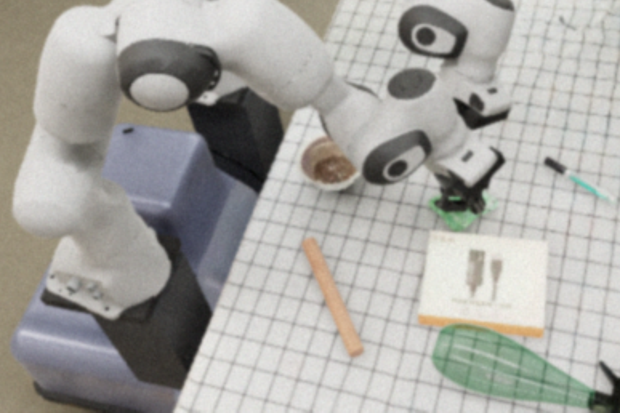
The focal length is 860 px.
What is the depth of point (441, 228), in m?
1.550
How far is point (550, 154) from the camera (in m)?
1.621
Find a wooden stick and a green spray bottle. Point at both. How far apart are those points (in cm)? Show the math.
Wooden stick: pixel (354, 343), depth: about 140.4 cm
Green spray bottle: pixel (523, 375), depth: about 128.7 cm
Gap in the image plane: about 25.0 cm
Depth gap = 140.4 - 128.7 = 11.7 cm
Distance = sqrt(gap in the image plane^2 + depth gap^2) = sqrt(25.0^2 + 11.7^2) = 27.6 cm
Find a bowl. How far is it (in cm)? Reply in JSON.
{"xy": [305, 151], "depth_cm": 163.3}
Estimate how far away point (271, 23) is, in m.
1.034
